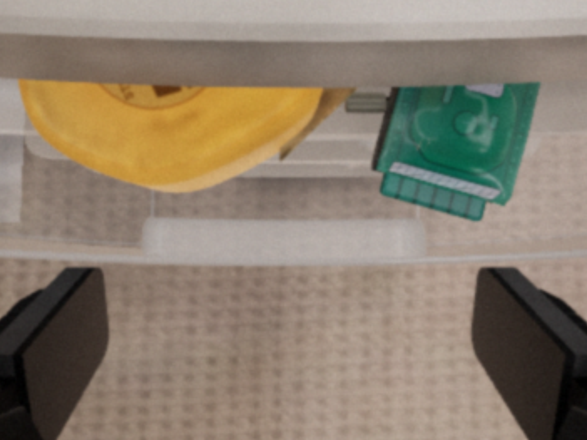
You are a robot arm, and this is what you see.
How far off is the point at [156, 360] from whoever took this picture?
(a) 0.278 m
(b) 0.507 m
a
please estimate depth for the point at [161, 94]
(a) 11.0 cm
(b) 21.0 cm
a
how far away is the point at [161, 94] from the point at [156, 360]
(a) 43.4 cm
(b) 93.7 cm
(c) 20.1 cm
c
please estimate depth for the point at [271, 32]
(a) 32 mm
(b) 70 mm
b
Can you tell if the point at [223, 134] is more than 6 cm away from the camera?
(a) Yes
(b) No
a
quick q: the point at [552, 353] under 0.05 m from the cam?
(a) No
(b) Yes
a
